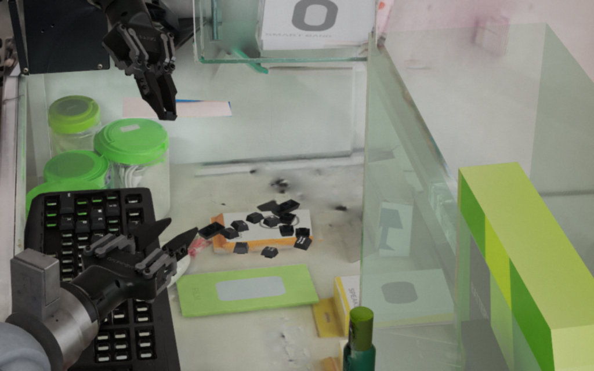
Along the camera's viewing axis, the paper seen at 198,111 is 2.0 m out.
The camera sees the wide black keycap seen at 282,208 at a depth of 1.8 m.
Comparing how far the point at 546,367 and the point at 521,184 are from the camera, the nearer is the point at 546,367.
Seen from the camera, the point at 57,46 lies further off than the point at 588,299 by about 0.9 m.
The Euclidean distance from the green bottle seen at 363,352 to the wide black keycap seen at 282,208 measures 0.4 m.
The estimated depth of the point at 531,259 from the camera is 1.3 m.
